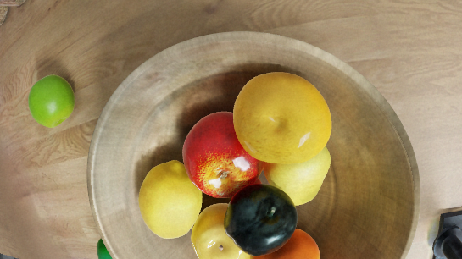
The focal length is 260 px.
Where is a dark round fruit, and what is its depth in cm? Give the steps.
Pixel: (267, 216)
Opposite edges: (234, 244), (285, 193)
Apparent size = √((285 - 234)² + (244 - 193)²) = 72 px
Actual size ≈ 6.4 cm
Depth = focal length · actual size / apparent size = 260 · 6.4 / 72 = 23.1 cm
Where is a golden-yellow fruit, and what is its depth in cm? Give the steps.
Pixel: (282, 120)
Opposite edges: (233, 118), (331, 118)
Apparent size = 331 - 233 = 98 px
Actual size ≈ 7.2 cm
Depth = focal length · actual size / apparent size = 260 · 7.2 / 98 = 19.1 cm
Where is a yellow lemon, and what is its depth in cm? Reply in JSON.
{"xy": [176, 213], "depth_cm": 24.1}
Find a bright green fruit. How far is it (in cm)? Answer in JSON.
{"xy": [47, 112], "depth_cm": 28.1}
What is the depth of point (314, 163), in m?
0.218
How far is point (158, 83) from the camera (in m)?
0.208
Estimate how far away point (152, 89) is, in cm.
21.1
